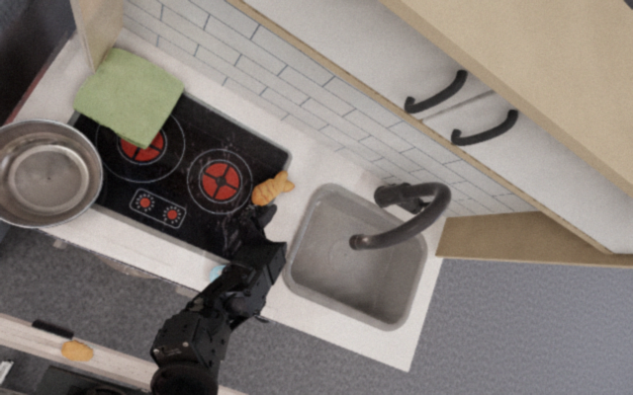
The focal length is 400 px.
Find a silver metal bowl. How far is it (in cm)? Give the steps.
Location: (36, 185)
Edge pixels: (51, 119), (51, 226)
Apparent size = 226 - 119 = 107 px
True size ≈ 11.9 cm
Distance = focal length · true size / apparent size = 400 · 11.9 / 107 = 44.5 cm
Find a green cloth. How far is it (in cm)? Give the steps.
Location: (138, 92)
Edge pixels: (108, 127), (149, 61)
Apparent size = √((149 - 108)² + (127 - 61)²) = 78 px
True size ≈ 10.5 cm
Distance = focal length · true size / apparent size = 400 · 10.5 / 78 = 53.8 cm
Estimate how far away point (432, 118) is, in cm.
34.4
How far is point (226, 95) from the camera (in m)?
0.59
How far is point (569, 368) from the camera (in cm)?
177.6
